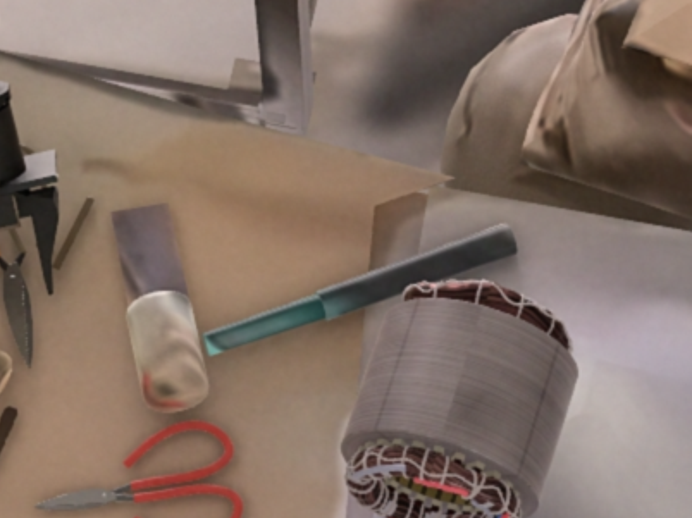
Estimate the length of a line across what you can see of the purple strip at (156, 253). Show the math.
Real span ~ 4.5 cm
Endpoints: (120, 260), (178, 249)
Span in the image = sqrt((178 - 120)**2 + (260 - 249)**2) = 59 px
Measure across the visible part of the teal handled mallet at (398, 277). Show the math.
Real span ~ 25.0 cm
Endpoints: (205, 345), (514, 237)
Span in the image = sqrt((514 - 205)**2 + (345 - 237)**2) = 327 px
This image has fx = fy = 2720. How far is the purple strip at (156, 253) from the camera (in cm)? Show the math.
Distance from the camera = focal length * real span / span in the image = 2720 * 4.5 / 59 = 207.5 cm
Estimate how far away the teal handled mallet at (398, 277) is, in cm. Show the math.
Distance from the camera = focal length * real span / span in the image = 2720 * 25.0 / 327 = 208.0 cm
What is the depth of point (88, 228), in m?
2.119
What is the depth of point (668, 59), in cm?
230.7
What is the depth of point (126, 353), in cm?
207.2
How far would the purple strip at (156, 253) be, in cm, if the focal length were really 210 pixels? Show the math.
Distance from the camera = focal length * real span / span in the image = 210 * 4.5 / 59 = 16.0 cm
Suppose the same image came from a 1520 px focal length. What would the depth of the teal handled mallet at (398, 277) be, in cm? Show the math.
Distance from the camera = focal length * real span / span in the image = 1520 * 25.0 / 327 = 116.2 cm
